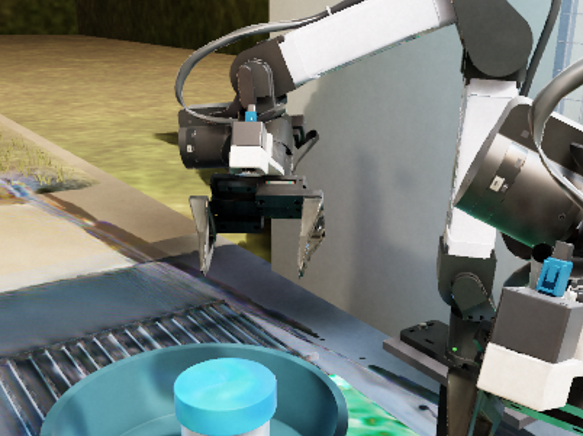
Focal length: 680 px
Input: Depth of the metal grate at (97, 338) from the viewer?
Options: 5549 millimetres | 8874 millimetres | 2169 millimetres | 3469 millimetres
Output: 2169 millimetres
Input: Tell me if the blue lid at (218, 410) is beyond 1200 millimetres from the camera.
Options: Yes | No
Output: No
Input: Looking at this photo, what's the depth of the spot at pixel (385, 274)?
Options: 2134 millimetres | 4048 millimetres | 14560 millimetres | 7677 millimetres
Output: 2134 millimetres
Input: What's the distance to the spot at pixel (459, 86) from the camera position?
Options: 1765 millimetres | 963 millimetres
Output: 1765 millimetres
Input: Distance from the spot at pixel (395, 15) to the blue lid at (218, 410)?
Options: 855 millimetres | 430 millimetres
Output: 430 millimetres
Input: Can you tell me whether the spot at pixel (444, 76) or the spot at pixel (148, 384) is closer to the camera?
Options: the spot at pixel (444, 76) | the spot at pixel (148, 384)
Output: the spot at pixel (148, 384)
